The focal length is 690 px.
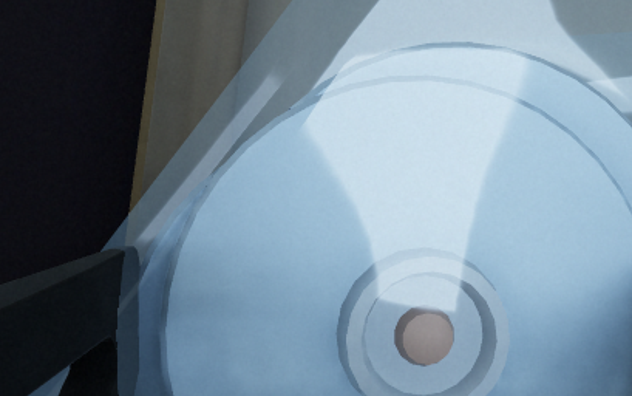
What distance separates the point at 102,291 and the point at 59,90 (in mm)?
141

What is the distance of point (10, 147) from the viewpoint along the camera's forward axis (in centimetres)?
20.9

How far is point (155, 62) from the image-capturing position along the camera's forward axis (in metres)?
0.14

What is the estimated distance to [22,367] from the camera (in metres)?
0.07

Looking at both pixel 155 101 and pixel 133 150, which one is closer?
pixel 155 101

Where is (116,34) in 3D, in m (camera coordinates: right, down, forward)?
(-0.060, -0.049, 0.213)

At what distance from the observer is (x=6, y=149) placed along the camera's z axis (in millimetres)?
209

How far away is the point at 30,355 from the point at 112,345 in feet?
0.07

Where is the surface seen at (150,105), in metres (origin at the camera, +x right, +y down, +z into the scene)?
(-0.032, -0.018, 0.134)

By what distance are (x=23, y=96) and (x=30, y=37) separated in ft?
0.06

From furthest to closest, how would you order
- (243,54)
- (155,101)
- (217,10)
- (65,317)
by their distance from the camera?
(243,54)
(217,10)
(155,101)
(65,317)

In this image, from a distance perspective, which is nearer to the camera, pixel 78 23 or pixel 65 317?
pixel 65 317

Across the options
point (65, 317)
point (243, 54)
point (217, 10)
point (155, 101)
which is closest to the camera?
point (65, 317)

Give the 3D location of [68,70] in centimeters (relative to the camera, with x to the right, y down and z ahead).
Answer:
(-7.4, -3.8, 21.2)

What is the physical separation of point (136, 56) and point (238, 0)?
38 millimetres

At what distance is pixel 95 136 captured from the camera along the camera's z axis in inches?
8.23

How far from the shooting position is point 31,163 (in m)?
0.21

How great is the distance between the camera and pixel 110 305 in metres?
0.09

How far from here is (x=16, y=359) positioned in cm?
6.6

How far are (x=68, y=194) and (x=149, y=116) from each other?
3.38 inches

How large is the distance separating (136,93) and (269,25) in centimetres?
4.5

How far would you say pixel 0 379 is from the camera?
63mm

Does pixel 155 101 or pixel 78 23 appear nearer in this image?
pixel 155 101
